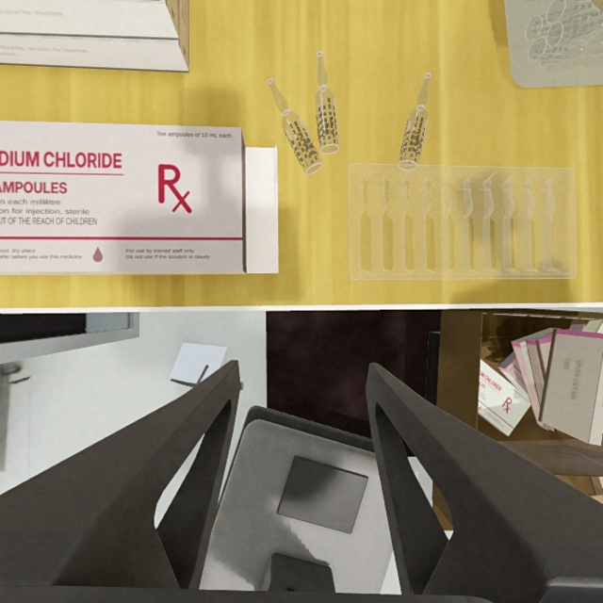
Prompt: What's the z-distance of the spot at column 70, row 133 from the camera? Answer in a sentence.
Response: The depth is 21.1 centimeters.

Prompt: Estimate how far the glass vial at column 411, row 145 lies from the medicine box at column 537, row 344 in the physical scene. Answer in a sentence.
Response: That's roughly 65.3 centimeters.

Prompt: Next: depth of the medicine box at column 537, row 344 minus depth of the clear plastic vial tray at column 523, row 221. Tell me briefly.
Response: 41.2 centimeters behind.

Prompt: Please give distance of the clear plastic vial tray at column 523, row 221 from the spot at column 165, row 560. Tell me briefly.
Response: approx 31.4 centimeters

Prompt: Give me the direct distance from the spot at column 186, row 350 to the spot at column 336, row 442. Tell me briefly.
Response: About 51.9 centimeters.

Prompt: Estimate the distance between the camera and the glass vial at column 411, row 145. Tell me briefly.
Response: Approximately 24.1 centimeters.

